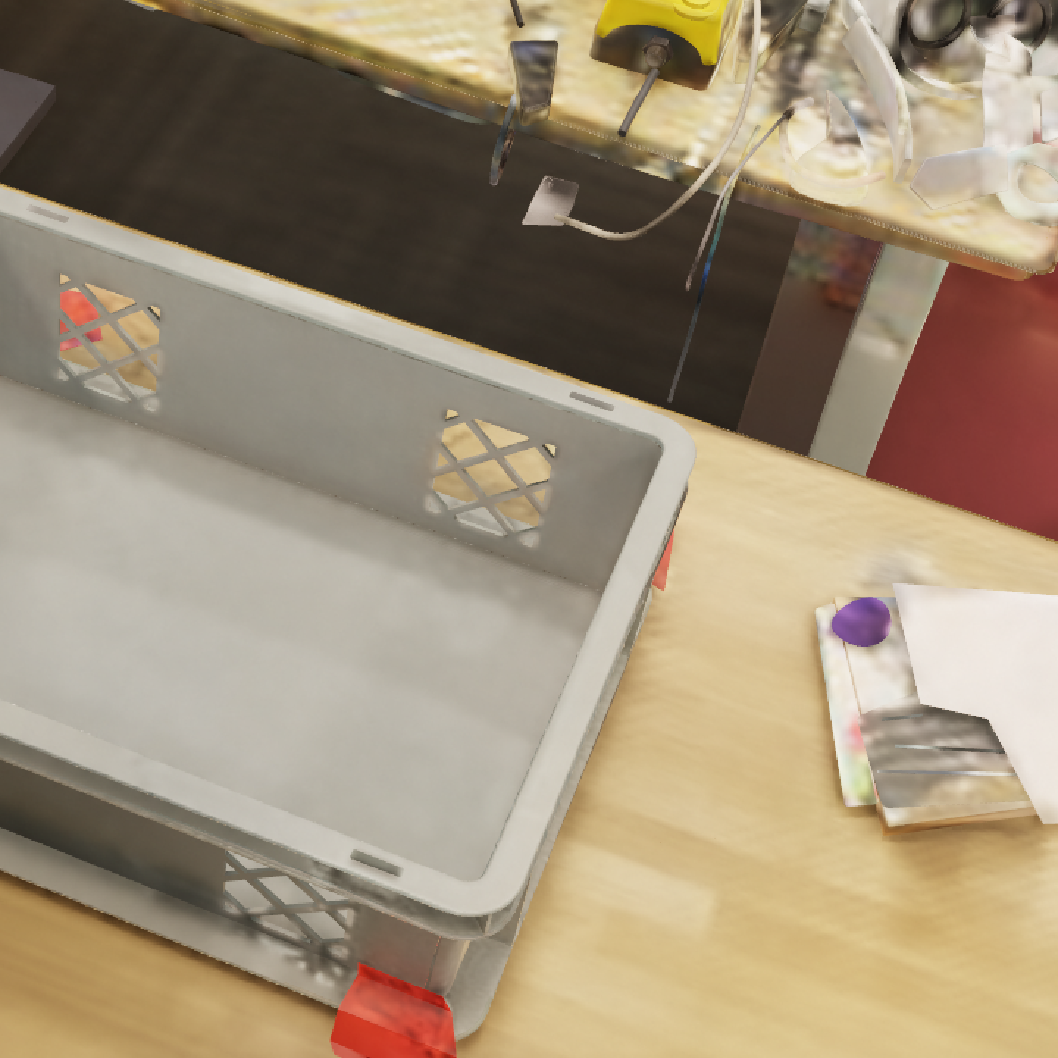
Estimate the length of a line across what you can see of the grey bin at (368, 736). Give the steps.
Physical size ≈ 31.1 cm
Edge pixels: (29, 882), (272, 280)
Size in the image = √((272 − 29)² + (882 − 280)²) = 649 px
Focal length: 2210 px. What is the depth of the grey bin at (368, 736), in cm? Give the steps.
Depth = focal length × physical size ÷ size in the image = 2210 × 31.1 ÷ 649 = 105.9 cm
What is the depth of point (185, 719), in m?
1.05
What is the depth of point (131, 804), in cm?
90.3
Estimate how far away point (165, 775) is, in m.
0.89
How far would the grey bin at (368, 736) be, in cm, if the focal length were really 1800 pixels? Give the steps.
Depth = focal length × physical size ÷ size in the image = 1800 × 31.1 ÷ 649 = 86.3 cm
